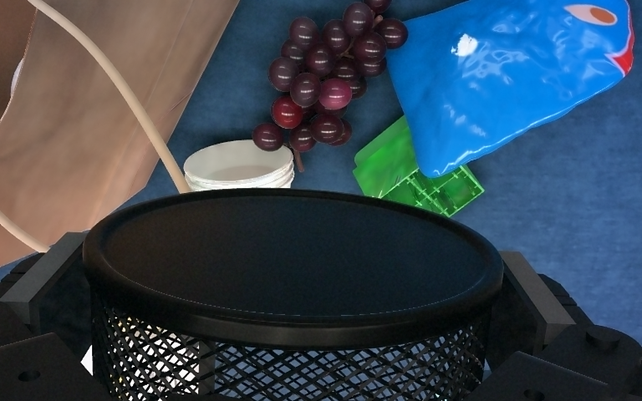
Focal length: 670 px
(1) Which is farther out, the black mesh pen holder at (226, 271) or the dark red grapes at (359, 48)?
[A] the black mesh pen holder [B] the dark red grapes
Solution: B
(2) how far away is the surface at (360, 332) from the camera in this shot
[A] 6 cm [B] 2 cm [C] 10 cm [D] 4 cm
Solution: C
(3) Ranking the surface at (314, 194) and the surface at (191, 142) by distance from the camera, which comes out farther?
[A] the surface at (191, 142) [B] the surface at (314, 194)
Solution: A
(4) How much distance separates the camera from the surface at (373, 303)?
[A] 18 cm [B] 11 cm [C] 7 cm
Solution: B
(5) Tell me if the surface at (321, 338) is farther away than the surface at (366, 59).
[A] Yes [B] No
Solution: B
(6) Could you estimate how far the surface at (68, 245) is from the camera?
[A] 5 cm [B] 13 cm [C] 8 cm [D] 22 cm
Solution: B
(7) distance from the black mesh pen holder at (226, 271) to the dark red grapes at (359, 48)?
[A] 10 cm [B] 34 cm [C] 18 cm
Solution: B
